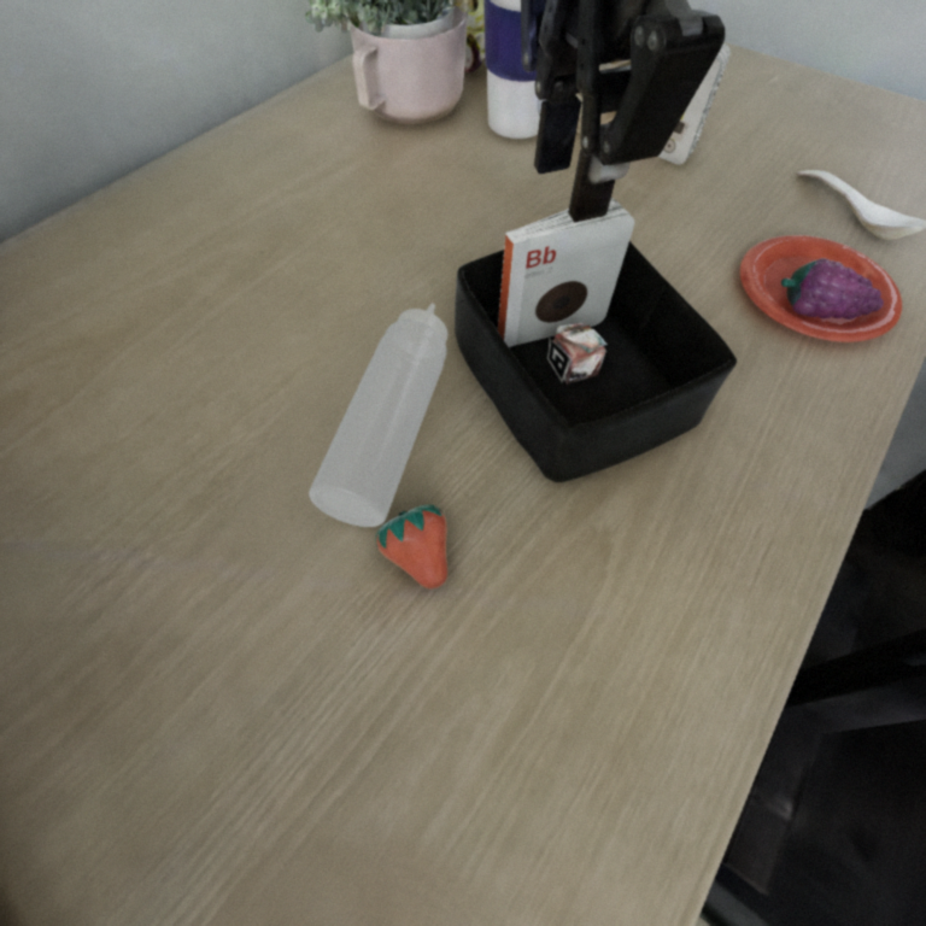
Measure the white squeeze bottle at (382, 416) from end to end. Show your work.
True size ≈ 15.2 cm
Edges: (341, 520), (420, 321)
Size in pixels = √((420 − 341)² + (520 − 321)²) = 214 px
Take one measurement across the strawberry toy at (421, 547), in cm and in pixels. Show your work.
True size ≈ 4.1 cm
Edges: (377, 547), (445, 547)
Size in pixels = 445 − 377 = 68 px
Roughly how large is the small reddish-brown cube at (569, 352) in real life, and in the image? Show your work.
True size ≈ 4.5 cm
Edges: (548, 359), (605, 342)
Size in pixels = √((605 − 548)² + (359 − 342)²) = 59 px
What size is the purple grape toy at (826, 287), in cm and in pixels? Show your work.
True size ≈ 7.7 cm
Edges: (782, 286), (880, 290)
Size in pixels = √((880 − 782)² + (290 − 286)²) = 98 px
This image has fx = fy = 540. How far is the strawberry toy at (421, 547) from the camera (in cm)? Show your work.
Depth = focal length × true size / size in pixels = 540 × 4.1 / 68 = 32.6 cm
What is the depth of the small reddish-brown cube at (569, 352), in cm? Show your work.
Depth = focal length × true size / size in pixels = 540 × 4.5 / 59 = 41.2 cm
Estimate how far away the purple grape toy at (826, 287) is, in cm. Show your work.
Depth = focal length × true size / size in pixels = 540 × 7.7 / 98 = 42.4 cm
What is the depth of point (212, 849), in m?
0.270
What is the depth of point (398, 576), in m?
0.343
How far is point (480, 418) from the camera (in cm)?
40.7
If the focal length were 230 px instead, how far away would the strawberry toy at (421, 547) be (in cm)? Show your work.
Depth = focal length × true size / size in pixels = 230 × 4.1 / 68 = 13.9 cm
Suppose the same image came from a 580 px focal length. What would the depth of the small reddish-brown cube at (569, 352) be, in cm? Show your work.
Depth = focal length × true size / size in pixels = 580 × 4.5 / 59 = 44.2 cm
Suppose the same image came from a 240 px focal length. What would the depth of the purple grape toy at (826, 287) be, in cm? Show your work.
Depth = focal length × true size / size in pixels = 240 × 7.7 / 98 = 18.9 cm
